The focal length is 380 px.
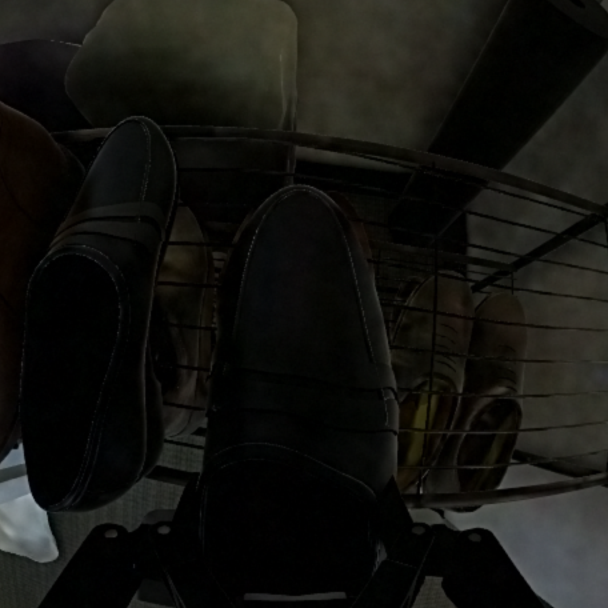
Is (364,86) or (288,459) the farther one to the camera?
(364,86)

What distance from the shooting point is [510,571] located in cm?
8.4

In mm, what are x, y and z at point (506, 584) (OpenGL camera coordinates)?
(61, -83, -79)

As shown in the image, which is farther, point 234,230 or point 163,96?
point 234,230

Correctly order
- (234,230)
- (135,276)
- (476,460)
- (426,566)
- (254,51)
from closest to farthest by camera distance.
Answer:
(426,566) → (135,276) → (254,51) → (476,460) → (234,230)

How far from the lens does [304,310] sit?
17.6 centimetres

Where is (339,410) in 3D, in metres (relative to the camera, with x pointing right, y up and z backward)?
(0.014, -0.041, -0.142)

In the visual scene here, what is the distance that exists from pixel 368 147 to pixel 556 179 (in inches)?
12.97

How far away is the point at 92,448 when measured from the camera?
0.16m

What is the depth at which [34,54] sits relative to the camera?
1.163ft

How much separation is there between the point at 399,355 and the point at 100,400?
0.32 meters

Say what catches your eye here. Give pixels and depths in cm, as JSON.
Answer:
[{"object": "dark shoe", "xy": [106, 244], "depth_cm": 19.1}]

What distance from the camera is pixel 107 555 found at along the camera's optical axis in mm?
90

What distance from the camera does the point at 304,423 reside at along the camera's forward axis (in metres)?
0.13

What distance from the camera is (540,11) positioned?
23.7cm

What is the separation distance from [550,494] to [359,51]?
579mm

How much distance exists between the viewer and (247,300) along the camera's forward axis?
0.601 feet

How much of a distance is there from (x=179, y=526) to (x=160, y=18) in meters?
0.47
